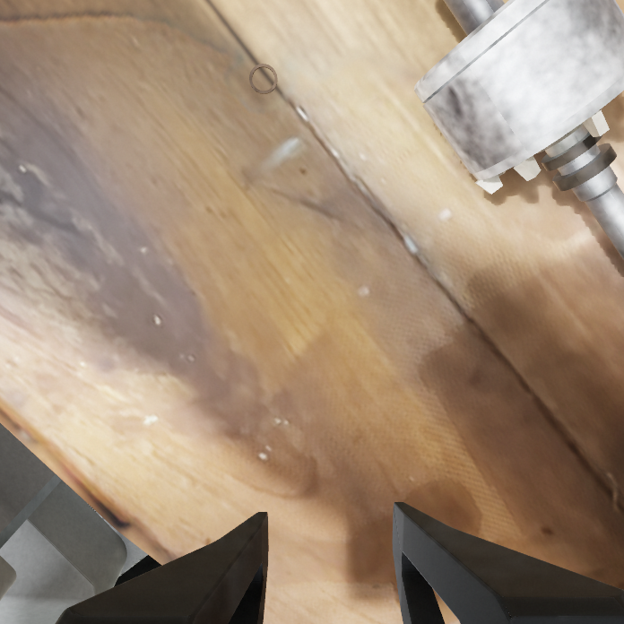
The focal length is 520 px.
* **the silver motor rotor at (485,84) z distance from camera:** 13.1 centimeters.
* **pixel (169,611) observed depth:** 7.1 centimeters.
* **estimated depth of pixel (317,558):** 20.4 centimeters.
